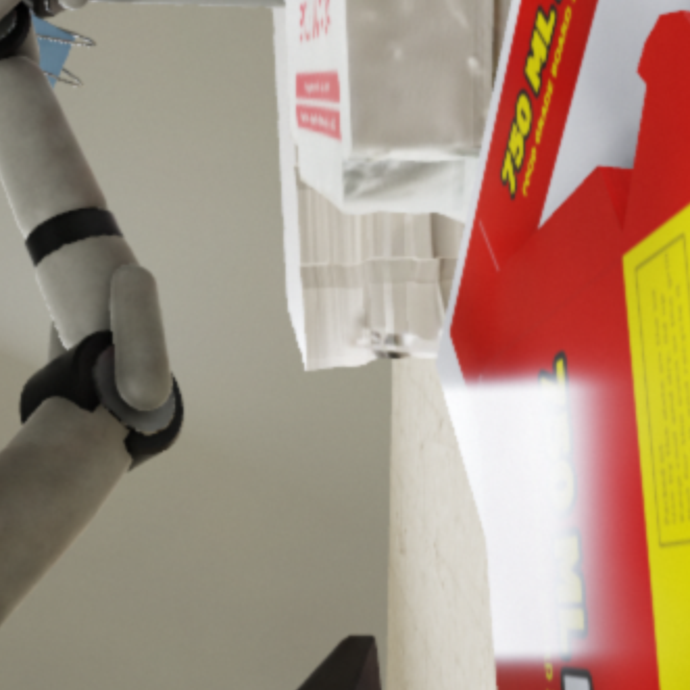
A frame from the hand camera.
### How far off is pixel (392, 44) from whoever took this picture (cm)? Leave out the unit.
63.7

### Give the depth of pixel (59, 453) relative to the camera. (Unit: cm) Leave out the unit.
66.9

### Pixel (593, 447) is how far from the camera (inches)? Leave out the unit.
10.4

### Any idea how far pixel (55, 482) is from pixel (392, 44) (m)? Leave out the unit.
0.312

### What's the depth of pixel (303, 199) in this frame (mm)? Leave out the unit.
1966

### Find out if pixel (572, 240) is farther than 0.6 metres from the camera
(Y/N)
N

